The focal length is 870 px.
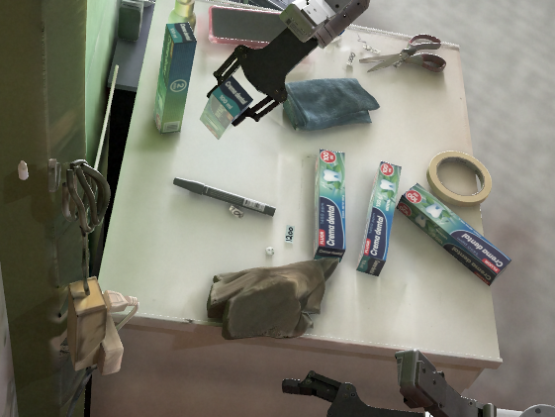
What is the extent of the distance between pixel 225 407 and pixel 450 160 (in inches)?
20.80

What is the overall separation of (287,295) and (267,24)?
57.7cm

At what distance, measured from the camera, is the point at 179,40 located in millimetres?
1182

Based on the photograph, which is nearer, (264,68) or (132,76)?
(264,68)

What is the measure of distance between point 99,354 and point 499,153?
2.02 metres

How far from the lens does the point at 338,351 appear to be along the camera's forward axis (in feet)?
3.90

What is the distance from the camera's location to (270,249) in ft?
3.99

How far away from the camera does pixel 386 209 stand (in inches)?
49.53

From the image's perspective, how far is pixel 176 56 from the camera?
119.8cm

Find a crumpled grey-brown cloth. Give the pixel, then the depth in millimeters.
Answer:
[287, 308], 1112 millimeters

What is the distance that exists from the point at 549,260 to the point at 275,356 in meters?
1.55

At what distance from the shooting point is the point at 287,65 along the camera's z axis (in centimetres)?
109.4

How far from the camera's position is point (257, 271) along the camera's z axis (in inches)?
43.97

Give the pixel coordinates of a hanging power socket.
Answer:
[93, 331]

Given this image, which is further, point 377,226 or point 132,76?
point 132,76

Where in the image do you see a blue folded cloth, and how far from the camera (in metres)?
(304, 115), 1.363 metres

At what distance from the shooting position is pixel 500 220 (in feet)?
8.50

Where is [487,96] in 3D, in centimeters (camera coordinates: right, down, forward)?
(71.3, -38.0, 292.6)

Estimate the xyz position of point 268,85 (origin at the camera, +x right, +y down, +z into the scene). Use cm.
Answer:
(-1.1, -15.5, 109.5)

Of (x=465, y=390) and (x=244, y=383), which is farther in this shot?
(x=465, y=390)

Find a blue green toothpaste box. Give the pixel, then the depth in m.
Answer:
(325, 183), 1.276 m
